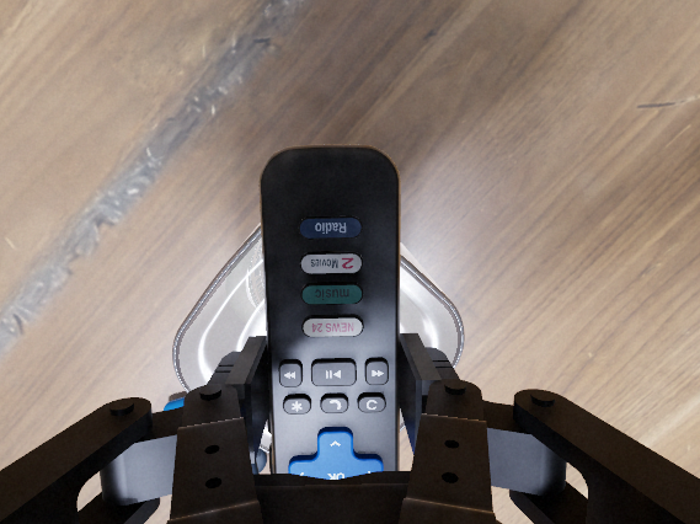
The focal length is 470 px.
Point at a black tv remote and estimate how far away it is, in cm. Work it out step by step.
Position in the image: (332, 309)
Opposite edges: (264, 311), (399, 311)
Span in the image = 399 - 264 = 135 px
Physical span ~ 3.9 cm
Depth = focal length * physical span / span in the image = 470 * 3.9 / 135 = 13.6 cm
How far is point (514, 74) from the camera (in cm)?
26.7
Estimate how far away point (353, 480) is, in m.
0.082
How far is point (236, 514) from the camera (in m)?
0.061
